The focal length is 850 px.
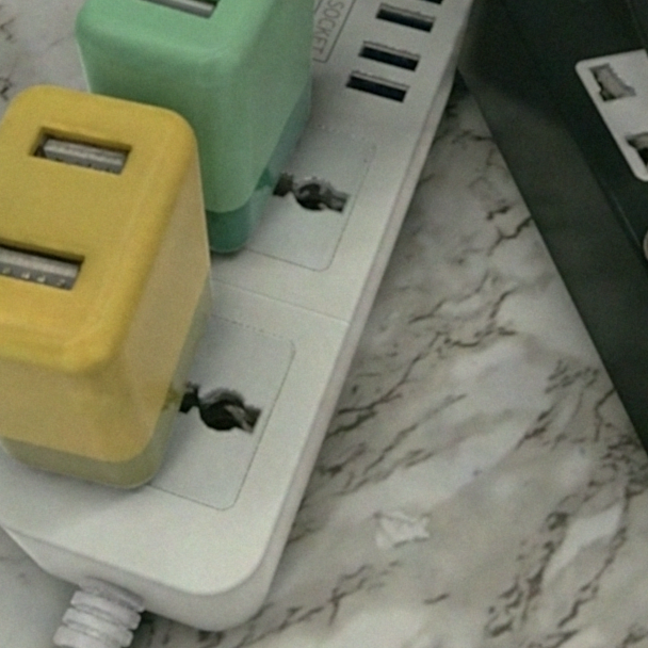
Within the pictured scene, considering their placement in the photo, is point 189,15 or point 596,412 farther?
point 596,412

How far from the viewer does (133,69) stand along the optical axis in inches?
4.94

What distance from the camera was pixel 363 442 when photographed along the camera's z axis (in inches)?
6.97

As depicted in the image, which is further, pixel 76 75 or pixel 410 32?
pixel 76 75

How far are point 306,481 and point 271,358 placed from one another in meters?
0.030

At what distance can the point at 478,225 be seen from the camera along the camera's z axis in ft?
0.680

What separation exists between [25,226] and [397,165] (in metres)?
0.088

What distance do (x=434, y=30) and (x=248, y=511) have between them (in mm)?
117

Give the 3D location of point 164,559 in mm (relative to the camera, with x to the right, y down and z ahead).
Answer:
(-25, 37, 131)

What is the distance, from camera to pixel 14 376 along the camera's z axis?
0.340ft

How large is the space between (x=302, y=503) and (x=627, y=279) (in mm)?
79

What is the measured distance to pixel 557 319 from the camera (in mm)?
195

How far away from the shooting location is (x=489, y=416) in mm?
182

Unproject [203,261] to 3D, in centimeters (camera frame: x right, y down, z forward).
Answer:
(-1.9, -1.0, 13.6)

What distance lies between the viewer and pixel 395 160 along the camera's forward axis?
0.175 metres

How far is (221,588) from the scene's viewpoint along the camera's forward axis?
0.425 ft

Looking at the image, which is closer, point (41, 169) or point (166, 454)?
point (41, 169)
